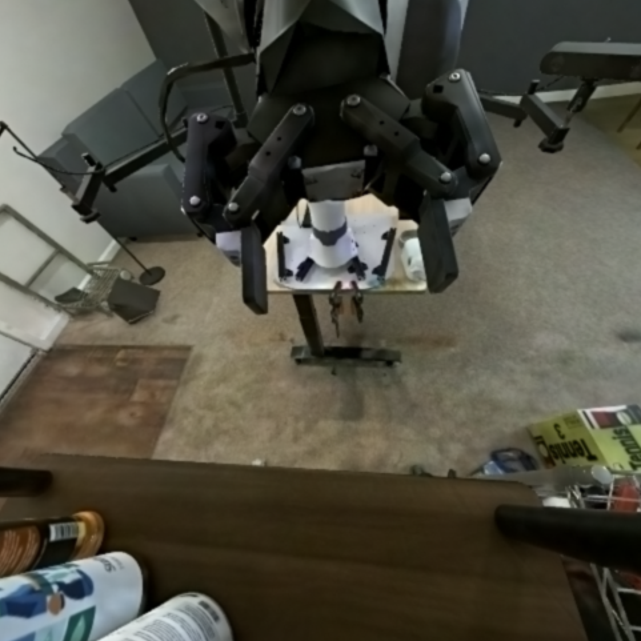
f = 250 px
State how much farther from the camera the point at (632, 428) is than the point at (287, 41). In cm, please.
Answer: 72.0 centimetres
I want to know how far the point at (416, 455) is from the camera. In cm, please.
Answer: 114.0 centimetres
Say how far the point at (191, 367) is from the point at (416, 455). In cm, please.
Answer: 145.2 centimetres
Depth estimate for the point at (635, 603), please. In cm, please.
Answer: 38.3 centimetres
